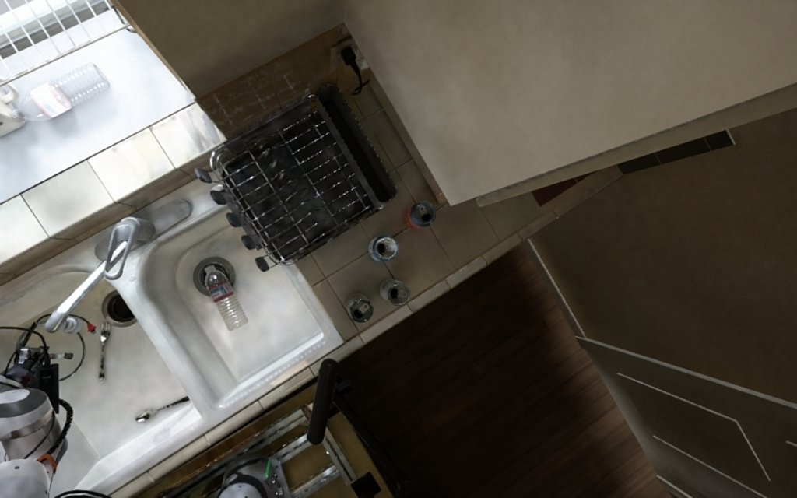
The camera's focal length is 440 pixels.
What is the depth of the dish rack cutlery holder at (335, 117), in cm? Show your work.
Real span ≈ 32.3 cm
Edge pixels: (321, 87), (389, 203)
Apparent span = √((389 − 321)² + (203 − 87)²) = 134 px
Distance from the camera = focal length × real span / apparent span = 440 × 32.3 / 134 = 106.1 cm
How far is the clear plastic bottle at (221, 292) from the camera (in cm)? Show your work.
Real span ≈ 18.7 cm
Edge pixels: (210, 270), (239, 327)
Apparent span = √((239 − 210)² + (327 − 270)²) = 64 px
Distance from the camera = focal length × real span / apparent span = 440 × 18.7 / 64 = 128.6 cm
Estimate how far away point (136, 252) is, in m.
1.10
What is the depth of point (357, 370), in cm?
209.4
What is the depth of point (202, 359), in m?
1.19
